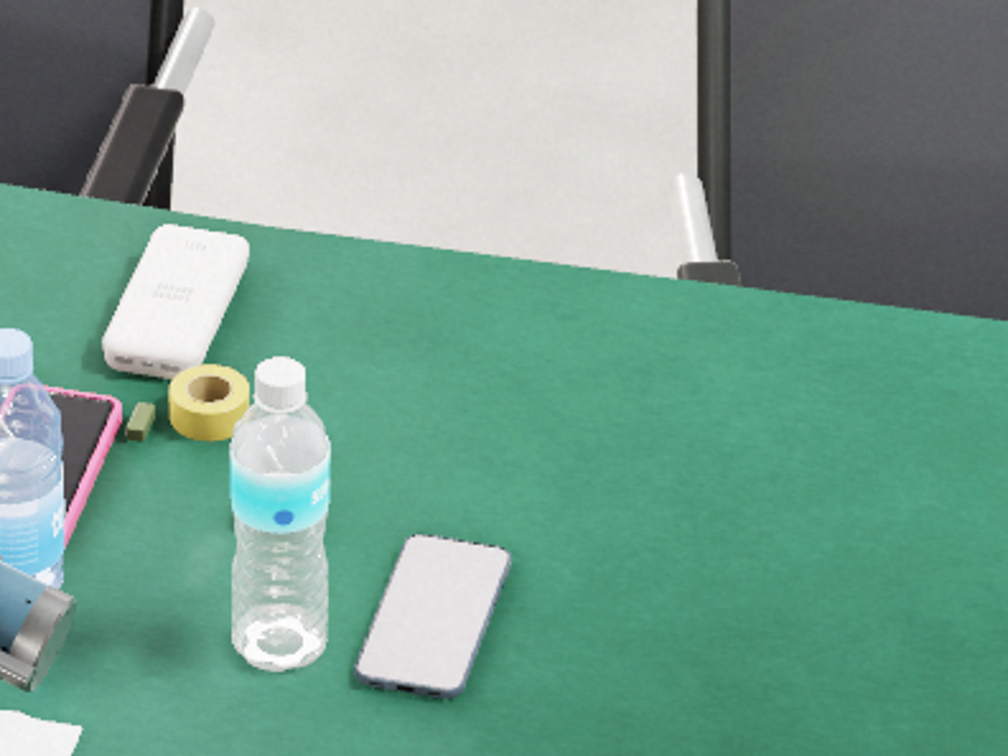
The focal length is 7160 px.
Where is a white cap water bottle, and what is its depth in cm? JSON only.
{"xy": [260, 477], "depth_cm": 445.0}
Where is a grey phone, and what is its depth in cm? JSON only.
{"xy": [446, 630], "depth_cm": 456.9}
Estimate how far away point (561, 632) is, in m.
4.579
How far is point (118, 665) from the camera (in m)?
4.563
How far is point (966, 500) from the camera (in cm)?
467.4
